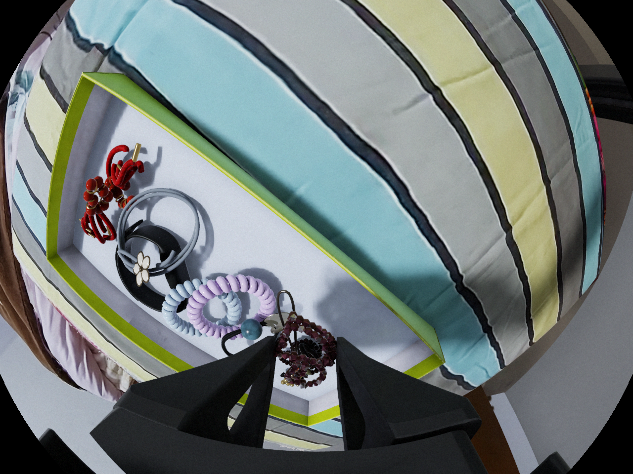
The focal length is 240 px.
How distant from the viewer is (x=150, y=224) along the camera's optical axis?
12.2 centimetres

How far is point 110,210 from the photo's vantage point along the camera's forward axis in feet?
0.390

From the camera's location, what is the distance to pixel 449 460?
0.021 m

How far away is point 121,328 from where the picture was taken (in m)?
0.130

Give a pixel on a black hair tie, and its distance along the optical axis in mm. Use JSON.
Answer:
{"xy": [253, 329], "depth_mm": 126}

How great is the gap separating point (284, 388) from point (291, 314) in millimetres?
158

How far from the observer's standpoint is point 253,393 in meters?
0.081

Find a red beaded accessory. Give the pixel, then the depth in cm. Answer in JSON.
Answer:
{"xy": [90, 211], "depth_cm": 9.1}

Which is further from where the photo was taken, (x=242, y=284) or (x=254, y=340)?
(x=254, y=340)

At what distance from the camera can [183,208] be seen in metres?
0.121

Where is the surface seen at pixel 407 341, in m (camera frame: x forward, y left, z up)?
(0.170, -0.074, -0.085)

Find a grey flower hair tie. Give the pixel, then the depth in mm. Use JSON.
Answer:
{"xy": [135, 267], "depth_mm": 104}

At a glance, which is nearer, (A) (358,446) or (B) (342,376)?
(A) (358,446)

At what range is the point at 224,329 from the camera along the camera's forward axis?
0.136 m

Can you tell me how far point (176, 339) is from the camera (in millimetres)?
162

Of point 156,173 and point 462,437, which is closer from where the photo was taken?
point 462,437

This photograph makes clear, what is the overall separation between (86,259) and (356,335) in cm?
23.4

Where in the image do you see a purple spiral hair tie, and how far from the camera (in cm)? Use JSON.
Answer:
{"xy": [204, 326], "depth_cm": 12.5}

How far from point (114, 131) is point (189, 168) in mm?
63

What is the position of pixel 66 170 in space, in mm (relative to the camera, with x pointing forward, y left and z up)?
(85, 158, 42)

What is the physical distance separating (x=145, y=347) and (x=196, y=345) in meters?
0.046
